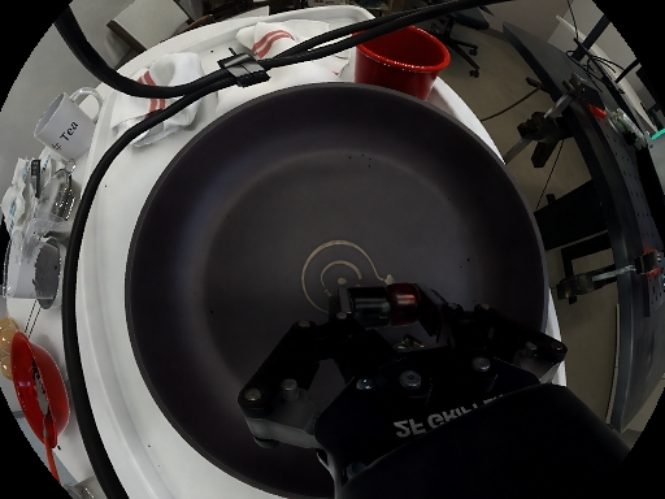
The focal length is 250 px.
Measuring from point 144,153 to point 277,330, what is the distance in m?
0.26

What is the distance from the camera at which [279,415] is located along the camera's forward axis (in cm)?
6.7

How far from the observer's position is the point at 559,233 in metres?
0.28

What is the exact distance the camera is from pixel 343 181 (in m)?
0.21

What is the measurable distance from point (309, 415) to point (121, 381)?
24.4 centimetres

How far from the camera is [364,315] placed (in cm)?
14.5

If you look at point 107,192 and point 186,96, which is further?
point 107,192

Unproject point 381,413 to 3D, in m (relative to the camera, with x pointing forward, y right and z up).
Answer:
(0.062, 0.014, -0.049)

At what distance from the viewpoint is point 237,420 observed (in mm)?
148

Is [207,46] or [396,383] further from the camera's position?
[207,46]

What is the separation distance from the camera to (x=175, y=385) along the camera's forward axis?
0.14 metres

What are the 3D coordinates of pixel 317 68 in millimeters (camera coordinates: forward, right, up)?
(189, -14, 170)

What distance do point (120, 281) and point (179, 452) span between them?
183 millimetres

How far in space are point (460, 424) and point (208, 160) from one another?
0.22 meters

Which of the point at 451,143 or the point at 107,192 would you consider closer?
the point at 451,143

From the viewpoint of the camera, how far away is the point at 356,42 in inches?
3.34

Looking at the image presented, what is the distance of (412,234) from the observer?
198 millimetres
